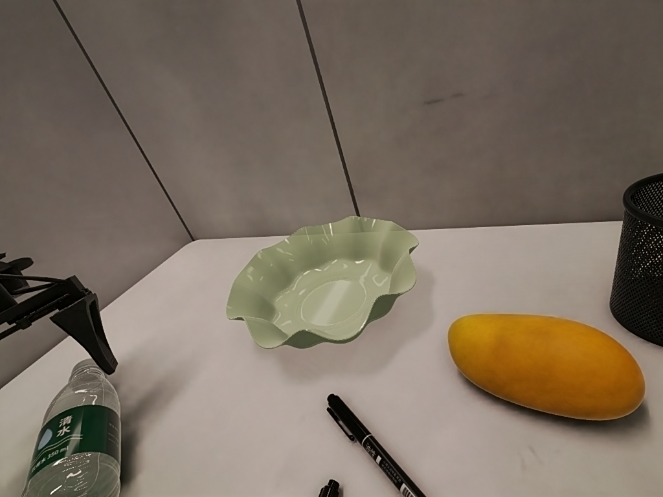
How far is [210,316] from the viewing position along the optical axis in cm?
45.0

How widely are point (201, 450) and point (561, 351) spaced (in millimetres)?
286

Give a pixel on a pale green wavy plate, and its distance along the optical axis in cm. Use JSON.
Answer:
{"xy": [294, 301], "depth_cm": 41.1}

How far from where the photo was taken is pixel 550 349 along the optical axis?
8.26 inches

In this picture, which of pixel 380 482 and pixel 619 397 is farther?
pixel 380 482

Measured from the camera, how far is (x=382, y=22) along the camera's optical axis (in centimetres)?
35.3

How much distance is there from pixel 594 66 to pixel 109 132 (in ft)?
2.26

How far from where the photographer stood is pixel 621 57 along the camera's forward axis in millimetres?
297

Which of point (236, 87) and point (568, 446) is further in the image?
point (236, 87)

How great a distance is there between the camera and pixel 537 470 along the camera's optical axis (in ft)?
0.66

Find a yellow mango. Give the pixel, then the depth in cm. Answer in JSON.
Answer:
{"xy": [557, 371], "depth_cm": 20.4}

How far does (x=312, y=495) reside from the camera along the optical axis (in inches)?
8.93

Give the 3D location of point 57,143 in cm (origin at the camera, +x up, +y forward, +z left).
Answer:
(16.2, 51.1, 42.5)

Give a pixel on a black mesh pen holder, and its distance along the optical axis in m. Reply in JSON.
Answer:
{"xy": [645, 305], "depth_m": 0.237}

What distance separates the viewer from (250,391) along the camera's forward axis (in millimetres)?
319

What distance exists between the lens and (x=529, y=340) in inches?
8.67

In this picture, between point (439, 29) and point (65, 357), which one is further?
point (65, 357)

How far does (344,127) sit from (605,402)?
37.7 centimetres

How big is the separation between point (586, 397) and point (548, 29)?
31.6cm

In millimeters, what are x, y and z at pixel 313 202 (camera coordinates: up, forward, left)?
(73, 530, 29)
